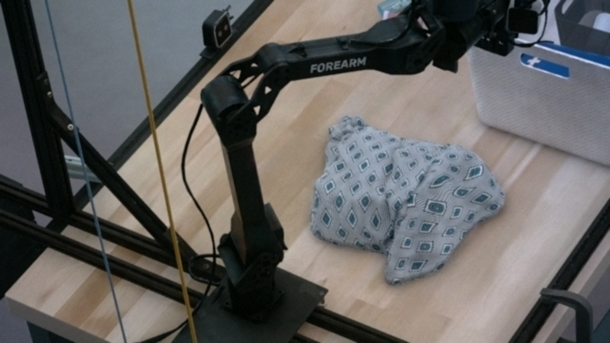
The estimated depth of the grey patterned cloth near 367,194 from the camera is 3.03 meters.
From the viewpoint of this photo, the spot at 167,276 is 3.05 meters away.
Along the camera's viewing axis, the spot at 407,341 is 2.89 meters out.
